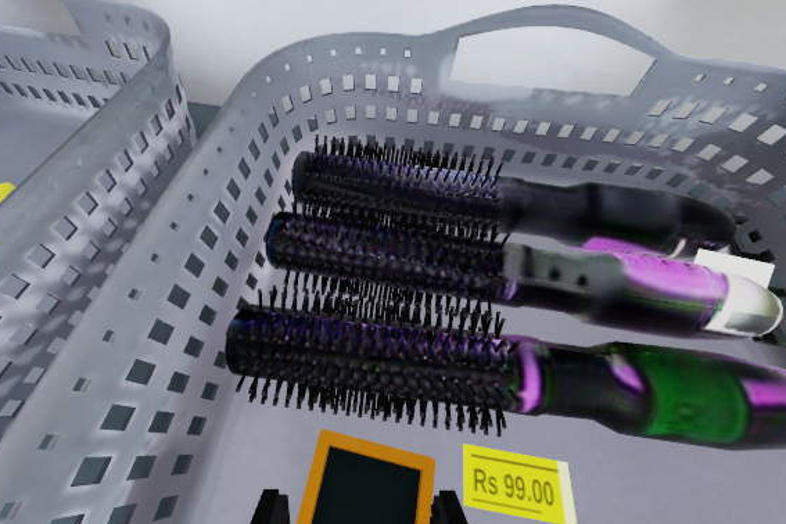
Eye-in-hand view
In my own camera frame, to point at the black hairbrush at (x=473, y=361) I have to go up.
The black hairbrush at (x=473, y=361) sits 10.2cm from the camera.
